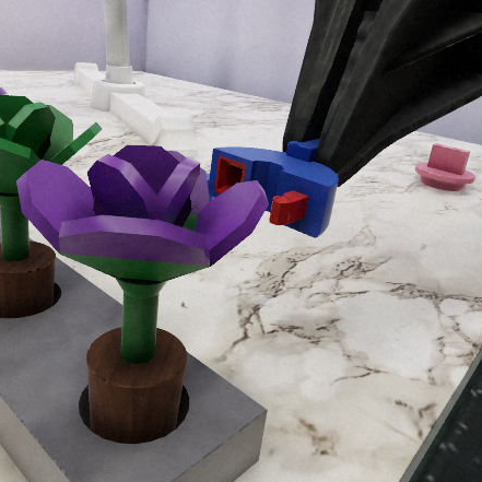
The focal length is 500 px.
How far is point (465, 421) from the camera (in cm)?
14.3
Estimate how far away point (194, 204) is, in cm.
11.1
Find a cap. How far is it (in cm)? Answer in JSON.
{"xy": [453, 174], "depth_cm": 37.5}
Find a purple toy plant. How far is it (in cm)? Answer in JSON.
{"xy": [160, 210], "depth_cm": 8.7}
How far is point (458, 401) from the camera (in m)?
0.174
